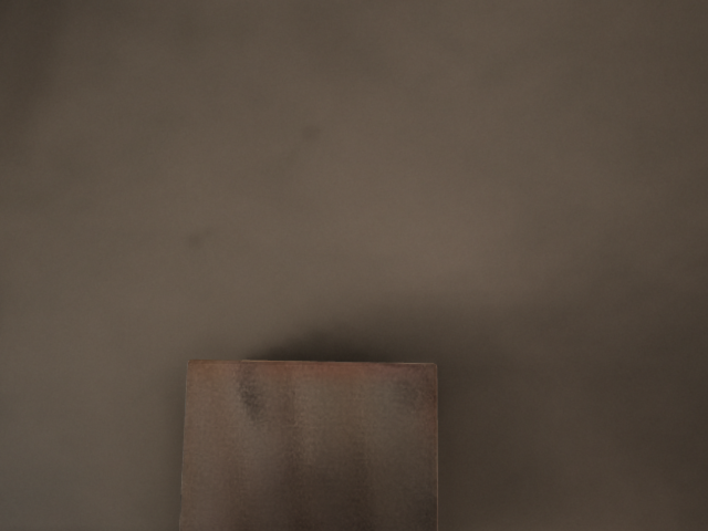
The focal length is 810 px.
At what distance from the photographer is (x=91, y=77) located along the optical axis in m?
0.214

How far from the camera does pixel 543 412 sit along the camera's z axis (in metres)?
0.203

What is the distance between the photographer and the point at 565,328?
0.207 m

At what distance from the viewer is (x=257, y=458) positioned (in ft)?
0.495

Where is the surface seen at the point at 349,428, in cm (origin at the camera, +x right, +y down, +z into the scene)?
(-0.1, 3.1, 15.2)

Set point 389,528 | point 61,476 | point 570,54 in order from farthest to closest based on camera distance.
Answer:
point 570,54, point 61,476, point 389,528

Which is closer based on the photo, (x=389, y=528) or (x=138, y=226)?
(x=389, y=528)

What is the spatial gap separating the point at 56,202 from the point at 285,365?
0.297 feet

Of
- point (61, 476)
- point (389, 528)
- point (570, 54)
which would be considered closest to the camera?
point (389, 528)

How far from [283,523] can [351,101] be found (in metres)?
0.113

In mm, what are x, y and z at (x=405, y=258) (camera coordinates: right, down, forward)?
(13, -2, 208)

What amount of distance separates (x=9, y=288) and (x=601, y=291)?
150 mm

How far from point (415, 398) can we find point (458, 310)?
5.7 centimetres

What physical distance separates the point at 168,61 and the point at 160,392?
0.284 ft

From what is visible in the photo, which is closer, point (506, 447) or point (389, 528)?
point (389, 528)

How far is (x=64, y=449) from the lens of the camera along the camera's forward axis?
0.198 m

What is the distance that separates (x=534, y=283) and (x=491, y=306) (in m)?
0.013

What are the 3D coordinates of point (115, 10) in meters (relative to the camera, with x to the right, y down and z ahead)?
(-0.064, -0.068, 0.217)

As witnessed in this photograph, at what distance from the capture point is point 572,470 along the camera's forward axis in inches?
7.90

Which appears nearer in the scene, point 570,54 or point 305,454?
point 305,454

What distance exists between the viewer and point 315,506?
150mm

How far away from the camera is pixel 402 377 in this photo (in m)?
0.154

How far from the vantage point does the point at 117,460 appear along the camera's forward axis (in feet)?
0.649
